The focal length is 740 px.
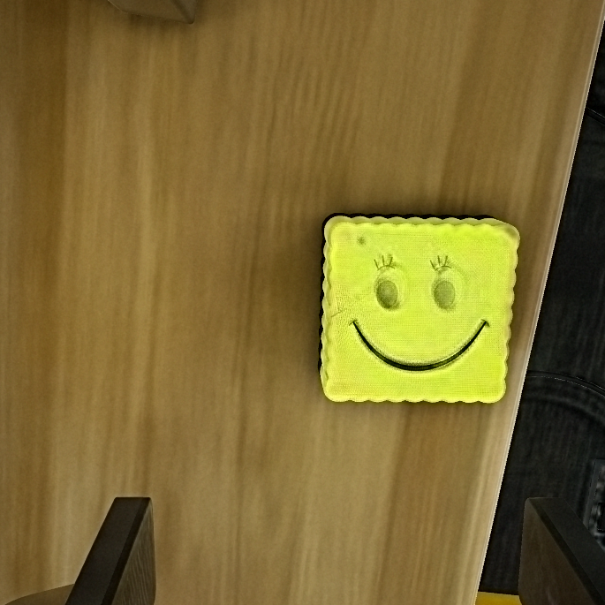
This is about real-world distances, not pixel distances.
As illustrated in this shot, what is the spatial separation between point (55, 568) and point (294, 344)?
4.23 inches

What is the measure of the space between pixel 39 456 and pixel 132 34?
0.128 meters

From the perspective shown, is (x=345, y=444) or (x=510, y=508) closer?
(x=345, y=444)

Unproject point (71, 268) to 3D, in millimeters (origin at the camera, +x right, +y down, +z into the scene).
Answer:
(-67, -10, 213)

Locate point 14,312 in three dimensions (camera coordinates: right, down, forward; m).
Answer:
(-0.085, 0.003, 0.215)

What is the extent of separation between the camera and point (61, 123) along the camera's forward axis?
0.204m

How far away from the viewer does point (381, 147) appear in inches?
8.24

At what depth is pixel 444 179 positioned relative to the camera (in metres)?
0.212

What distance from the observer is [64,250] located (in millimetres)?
212

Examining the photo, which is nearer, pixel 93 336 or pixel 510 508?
pixel 93 336

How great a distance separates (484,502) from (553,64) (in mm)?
134

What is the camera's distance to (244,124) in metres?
0.206

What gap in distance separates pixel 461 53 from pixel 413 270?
0.204 feet

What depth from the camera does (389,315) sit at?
0.199 metres

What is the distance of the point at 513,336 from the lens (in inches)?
8.79

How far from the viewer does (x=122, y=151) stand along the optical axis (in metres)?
0.206

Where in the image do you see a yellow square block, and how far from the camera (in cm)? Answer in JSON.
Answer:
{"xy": [381, 329], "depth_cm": 19.9}
